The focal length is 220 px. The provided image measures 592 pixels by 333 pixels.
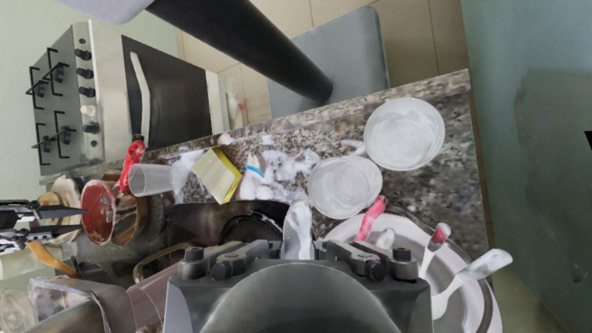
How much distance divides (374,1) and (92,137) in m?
1.418

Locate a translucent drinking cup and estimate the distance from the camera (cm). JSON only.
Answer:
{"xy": [175, 177], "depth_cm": 48.8}

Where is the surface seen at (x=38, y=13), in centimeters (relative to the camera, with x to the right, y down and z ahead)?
(-135.9, -80.6, 114.9)

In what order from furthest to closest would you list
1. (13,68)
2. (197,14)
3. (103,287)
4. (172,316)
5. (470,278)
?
1. (13,68)
2. (103,287)
3. (197,14)
4. (470,278)
5. (172,316)

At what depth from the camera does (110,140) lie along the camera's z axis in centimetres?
83.7

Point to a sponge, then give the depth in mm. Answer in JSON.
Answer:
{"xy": [222, 182], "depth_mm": 432}

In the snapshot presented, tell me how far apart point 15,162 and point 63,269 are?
35.34 inches

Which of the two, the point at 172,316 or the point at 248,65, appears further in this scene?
the point at 248,65

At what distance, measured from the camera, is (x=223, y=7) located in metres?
0.409

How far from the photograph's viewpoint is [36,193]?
1.069 meters

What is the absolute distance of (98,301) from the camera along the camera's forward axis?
40.7 centimetres

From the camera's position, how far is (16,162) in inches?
40.40

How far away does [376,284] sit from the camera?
0.243ft

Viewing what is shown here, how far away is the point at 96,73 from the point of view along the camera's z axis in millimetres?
820

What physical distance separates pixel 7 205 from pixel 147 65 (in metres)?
0.873

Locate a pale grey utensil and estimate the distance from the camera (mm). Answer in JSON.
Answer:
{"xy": [439, 307], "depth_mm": 270}

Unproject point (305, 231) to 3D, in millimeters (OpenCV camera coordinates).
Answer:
(8, 51, 172)

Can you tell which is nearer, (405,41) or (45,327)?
(45,327)

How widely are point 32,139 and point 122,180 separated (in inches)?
40.70

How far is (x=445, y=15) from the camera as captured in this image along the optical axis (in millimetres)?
986
